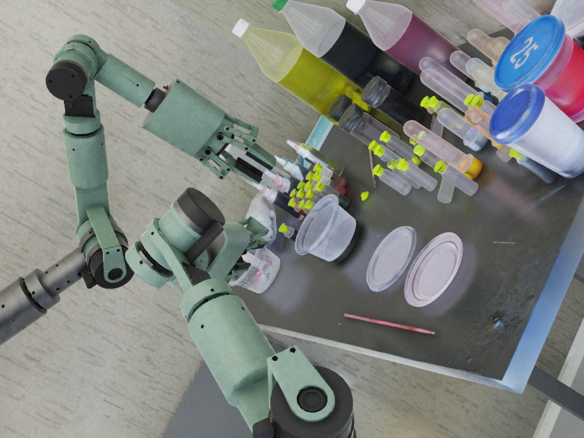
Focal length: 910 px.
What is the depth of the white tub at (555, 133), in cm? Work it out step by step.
Physical size: about 5.6 cm
Edges: (540, 164), (574, 122)
Size in pixels = sqrt((574 - 540)^2 + (164 - 122)^2) = 54 px
Distance from the camera = focal length * physical size / size in pixels = 910 * 5.6 / 54 = 94.4 cm
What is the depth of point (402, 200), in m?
1.303
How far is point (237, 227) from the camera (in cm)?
117.5
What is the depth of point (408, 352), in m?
1.067
